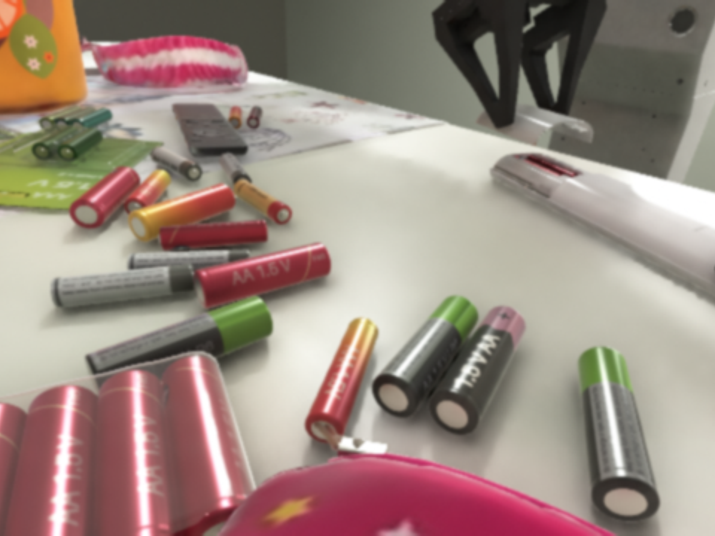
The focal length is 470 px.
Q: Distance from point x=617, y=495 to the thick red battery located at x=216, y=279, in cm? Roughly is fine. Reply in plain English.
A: Estimated: 13 centimeters.
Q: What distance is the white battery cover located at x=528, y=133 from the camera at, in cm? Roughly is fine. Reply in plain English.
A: It's about 27 centimeters away.
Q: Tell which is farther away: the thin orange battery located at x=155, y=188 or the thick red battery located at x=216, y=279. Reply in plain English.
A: The more distant is the thin orange battery.
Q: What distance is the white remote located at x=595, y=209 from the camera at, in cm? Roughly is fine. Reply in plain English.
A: That's 24 centimeters.
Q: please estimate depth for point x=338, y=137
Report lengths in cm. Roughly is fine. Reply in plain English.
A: Looks like 39 centimeters.
